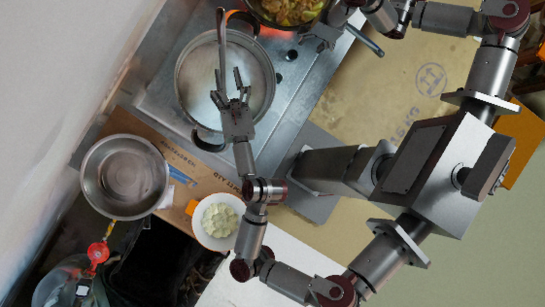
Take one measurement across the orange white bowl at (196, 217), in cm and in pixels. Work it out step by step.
Actual size ≈ 19.0 cm
Edges: (204, 246), (221, 192)
Size in pixels = sqrt((221 - 204)^2 + (246 - 192)^2) = 57 px
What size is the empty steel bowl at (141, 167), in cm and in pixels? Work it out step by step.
Actual size ≈ 27.4 cm
Edges: (79, 176), (169, 176)
Size in pixels = 169 - 79 = 90 px
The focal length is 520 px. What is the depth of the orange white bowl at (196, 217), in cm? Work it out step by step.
Depth = focal length * actual size / size in pixels = 520 * 19.0 / 57 = 173.3 cm
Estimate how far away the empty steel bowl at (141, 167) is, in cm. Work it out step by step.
Depth = focal length * actual size / size in pixels = 520 * 27.4 / 90 = 158.3 cm
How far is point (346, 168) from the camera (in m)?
1.858
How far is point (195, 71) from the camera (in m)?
1.559
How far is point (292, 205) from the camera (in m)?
2.610
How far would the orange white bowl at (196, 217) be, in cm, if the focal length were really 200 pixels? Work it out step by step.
Depth = focal length * actual size / size in pixels = 200 * 19.0 / 57 = 66.7 cm
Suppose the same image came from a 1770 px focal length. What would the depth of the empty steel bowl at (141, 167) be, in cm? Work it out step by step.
Depth = focal length * actual size / size in pixels = 1770 * 27.4 / 90 = 538.9 cm
